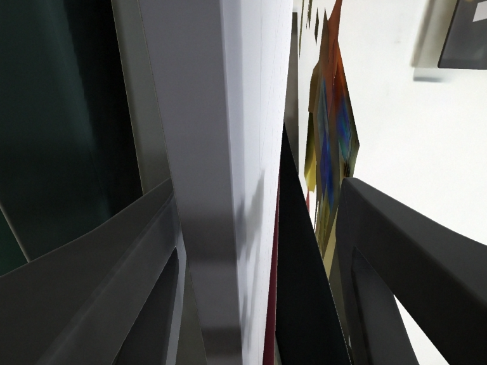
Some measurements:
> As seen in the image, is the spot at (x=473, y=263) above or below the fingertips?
Below
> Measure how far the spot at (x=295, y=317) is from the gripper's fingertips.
Approximately 10.8 in
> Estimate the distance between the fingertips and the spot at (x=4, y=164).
Approximately 2.9 in
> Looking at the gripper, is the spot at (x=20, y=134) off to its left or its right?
Left
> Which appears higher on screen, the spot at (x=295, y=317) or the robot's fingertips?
The robot's fingertips
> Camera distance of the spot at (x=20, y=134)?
Approximately 4.7 in
